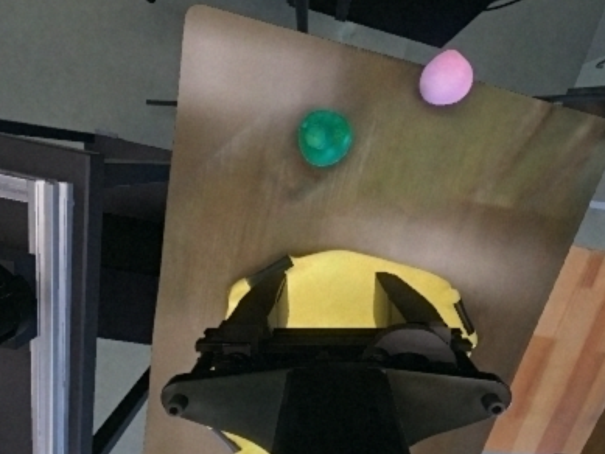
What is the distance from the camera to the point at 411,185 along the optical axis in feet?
0.83

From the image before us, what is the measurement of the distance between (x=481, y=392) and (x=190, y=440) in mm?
388

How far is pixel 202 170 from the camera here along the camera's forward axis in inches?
10.11

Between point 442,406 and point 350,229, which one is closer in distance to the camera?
point 442,406

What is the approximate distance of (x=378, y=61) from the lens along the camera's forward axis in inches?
8.94

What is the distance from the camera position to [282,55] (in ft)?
0.76

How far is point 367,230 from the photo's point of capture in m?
0.26

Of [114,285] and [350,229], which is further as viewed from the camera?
[114,285]

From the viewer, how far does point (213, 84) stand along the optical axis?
239mm

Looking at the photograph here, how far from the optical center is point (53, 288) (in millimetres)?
266

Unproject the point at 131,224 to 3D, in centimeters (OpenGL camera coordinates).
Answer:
(-48.5, 0.8, -79.9)

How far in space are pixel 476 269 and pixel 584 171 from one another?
152mm

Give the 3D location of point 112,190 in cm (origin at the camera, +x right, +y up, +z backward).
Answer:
(-57.1, 11.4, -85.0)

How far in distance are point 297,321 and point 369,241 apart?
0.12 metres

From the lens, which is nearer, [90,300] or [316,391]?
[316,391]

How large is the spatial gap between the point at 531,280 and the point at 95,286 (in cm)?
49.2

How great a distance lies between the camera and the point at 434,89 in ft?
0.66
